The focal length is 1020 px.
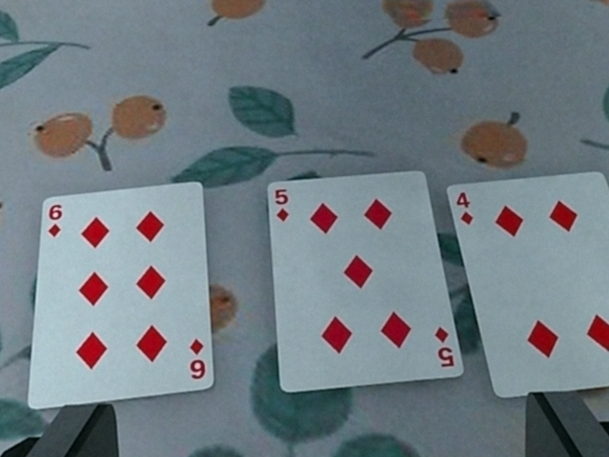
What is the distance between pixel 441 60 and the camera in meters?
0.41

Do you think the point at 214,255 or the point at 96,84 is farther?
the point at 96,84

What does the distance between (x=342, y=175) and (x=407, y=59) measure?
2.68 inches

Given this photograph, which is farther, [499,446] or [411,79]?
[411,79]

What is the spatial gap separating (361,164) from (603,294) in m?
0.10

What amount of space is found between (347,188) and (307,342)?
2.61 inches

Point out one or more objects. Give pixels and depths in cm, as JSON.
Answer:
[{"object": "thin rectangular slab", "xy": [514, 240], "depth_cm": 34.5}, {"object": "card", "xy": [120, 339], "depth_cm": 32.7}]

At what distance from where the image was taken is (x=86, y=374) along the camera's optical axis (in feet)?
1.05

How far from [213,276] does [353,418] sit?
7.2 cm

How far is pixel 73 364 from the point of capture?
322 mm

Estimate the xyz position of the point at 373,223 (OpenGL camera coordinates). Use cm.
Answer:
(2.4, 0.2, -35.2)

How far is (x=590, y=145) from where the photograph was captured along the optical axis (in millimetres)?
376

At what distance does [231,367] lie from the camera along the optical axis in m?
0.32

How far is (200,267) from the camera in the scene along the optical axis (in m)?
0.34

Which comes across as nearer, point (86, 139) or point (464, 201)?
point (464, 201)

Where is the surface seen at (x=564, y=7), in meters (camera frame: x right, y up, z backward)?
(0.110, 0.093, -0.427)

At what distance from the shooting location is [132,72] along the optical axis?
41.2cm

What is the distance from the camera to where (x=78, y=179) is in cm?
37.6
